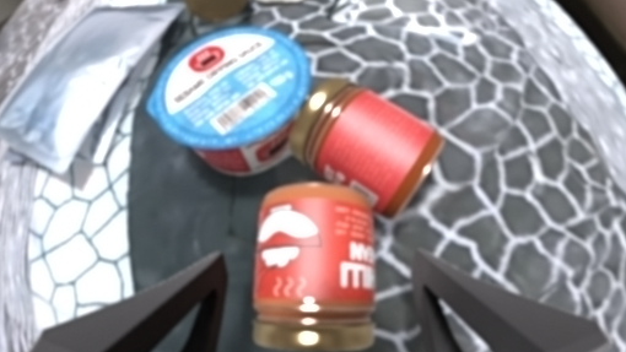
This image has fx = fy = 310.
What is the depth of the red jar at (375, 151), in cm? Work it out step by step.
Actual size ≈ 5.2 cm
Endpoints: (320, 115), (421, 182)
Size in pixels = √((421 − 320)² + (182 − 115)²) = 121 px
Distance from the camera = focal length × actual size ÷ size in pixels = 310 × 5.2 ÷ 121 = 13.3 cm
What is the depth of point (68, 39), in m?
0.189
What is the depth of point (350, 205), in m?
0.114
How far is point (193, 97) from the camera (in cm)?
13.8
